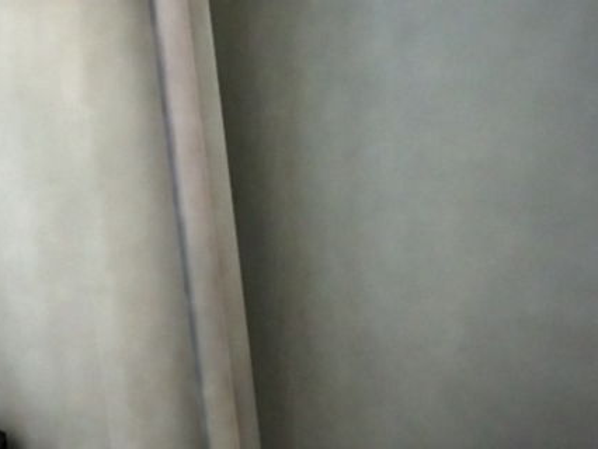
**Question:** Across and up/down, how far is the spot at column 264, row 143 from where the TCP is pointing? Report lengths in cm.
**Answer:** 0.9 centimetres right and 6.4 centimetres up

**Question:** Across and up/down, how far is the spot at column 254, row 23 from where the TCP is pointing? Report lengths in cm.
**Answer:** 0.6 centimetres right and 9.0 centimetres up

**Question:** Across and up/down, how far is the spot at column 239, row 142 from where the TCP is pointing? Report lengths in cm.
**Answer:** 0.3 centimetres right and 6.6 centimetres up

**Question:** what's the forward distance to the spot at column 264, row 143 from the fingertips along the gripper's pointing direction
Report lengths in cm.
**Answer:** 0.7 centimetres

